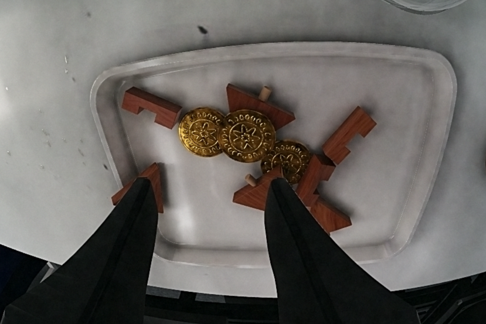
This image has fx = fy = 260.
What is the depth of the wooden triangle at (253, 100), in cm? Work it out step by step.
Real size ≈ 4.2 cm
Endpoints: (226, 90), (295, 118)
Size in pixels = √((295 − 226)² + (118 − 90)²) = 74 px
Depth = focal length × real size ÷ size in pixels = 260 × 4.2 ÷ 74 = 14.8 cm
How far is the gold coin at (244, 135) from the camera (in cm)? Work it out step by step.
Real size ≈ 3.4 cm
Endpoints: (216, 135), (275, 135)
Size in pixels = 275 − 216 = 59 px
Depth = focal length × real size ÷ size in pixels = 260 × 3.4 ÷ 59 = 15.0 cm
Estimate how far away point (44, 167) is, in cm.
21.6
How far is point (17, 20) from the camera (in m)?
0.139
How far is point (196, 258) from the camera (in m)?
0.220
